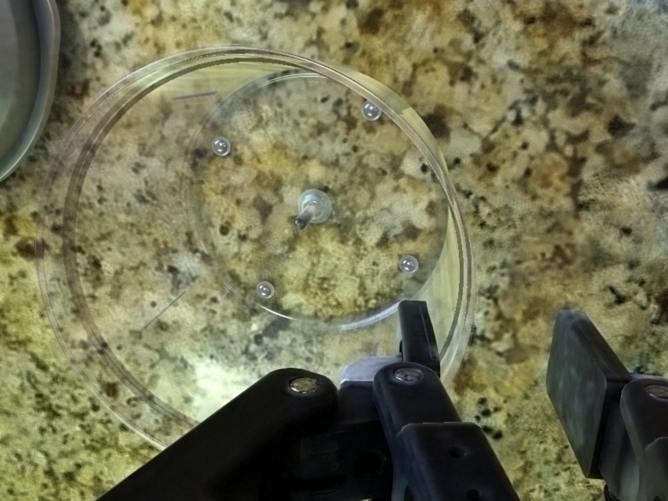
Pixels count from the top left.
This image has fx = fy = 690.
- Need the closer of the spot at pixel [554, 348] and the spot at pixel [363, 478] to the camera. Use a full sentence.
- Looking at the spot at pixel [554, 348] and the spot at pixel [363, 478], what sits nearer the lens is the spot at pixel [363, 478].
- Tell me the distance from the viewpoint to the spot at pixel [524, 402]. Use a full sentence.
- Looking through the camera, the spot at pixel [524, 402] is about 31.2 cm away.
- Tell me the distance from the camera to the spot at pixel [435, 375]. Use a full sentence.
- From the lens, the spot at pixel [435, 375] is about 12.3 cm away.
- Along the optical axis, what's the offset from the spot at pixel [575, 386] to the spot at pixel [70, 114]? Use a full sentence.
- The depth of the spot at pixel [70, 114] minus the depth of the spot at pixel [575, 386] comes out to 16.4 cm.
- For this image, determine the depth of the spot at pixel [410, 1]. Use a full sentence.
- The distance from the camera to the spot at pixel [410, 1] comes out to 27.1 cm.
